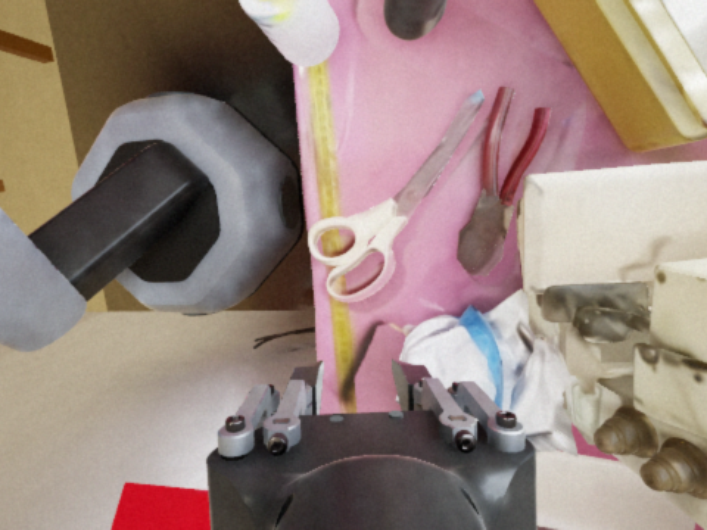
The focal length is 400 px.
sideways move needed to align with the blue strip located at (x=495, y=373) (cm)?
right 10.8
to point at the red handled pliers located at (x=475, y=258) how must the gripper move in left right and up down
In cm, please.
right 11.0, then up 5.5
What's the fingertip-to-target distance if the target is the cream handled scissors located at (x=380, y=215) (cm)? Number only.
17.6
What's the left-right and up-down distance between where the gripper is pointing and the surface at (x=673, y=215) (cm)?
right 20.3, then up 8.7
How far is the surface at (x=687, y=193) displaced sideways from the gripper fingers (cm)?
right 20.8
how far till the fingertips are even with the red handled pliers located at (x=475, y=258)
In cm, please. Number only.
13.3
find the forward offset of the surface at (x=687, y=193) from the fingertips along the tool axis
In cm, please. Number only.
2.9
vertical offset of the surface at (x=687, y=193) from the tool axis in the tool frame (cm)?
up 10.1
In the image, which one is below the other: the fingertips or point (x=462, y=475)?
point (x=462, y=475)
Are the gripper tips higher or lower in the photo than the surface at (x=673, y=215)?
lower
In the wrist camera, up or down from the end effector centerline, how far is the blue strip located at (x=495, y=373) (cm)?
down 3.0
